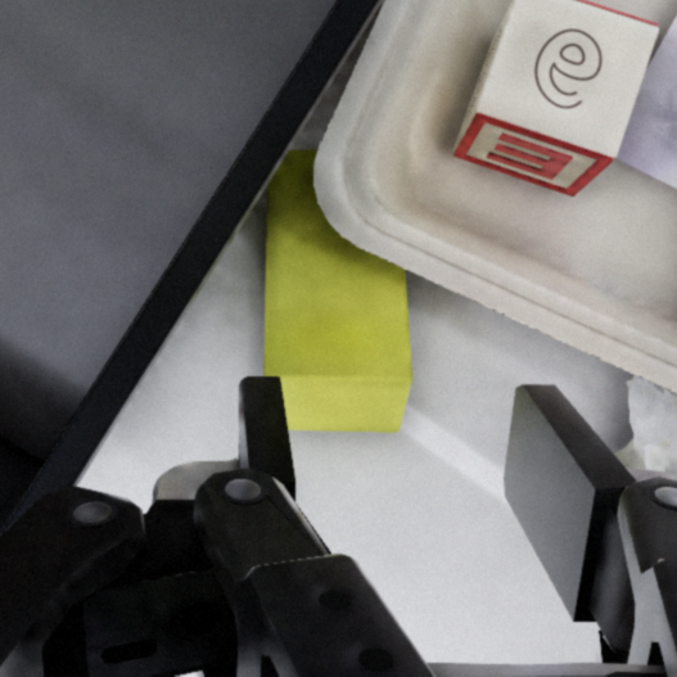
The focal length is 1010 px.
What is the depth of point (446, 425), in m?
0.224
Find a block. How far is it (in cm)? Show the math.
Position in the image: (589, 62)
Endpoints: (525, 180), (586, 0)
Size in pixels = √((586 - 525)² + (180 - 0)²) = 190 px
True size ≈ 4.1 cm
Depth = focal length × true size / size in pixels = 1010 × 4.1 / 190 = 21.8 cm
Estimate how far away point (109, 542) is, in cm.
11.4
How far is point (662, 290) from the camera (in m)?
0.225
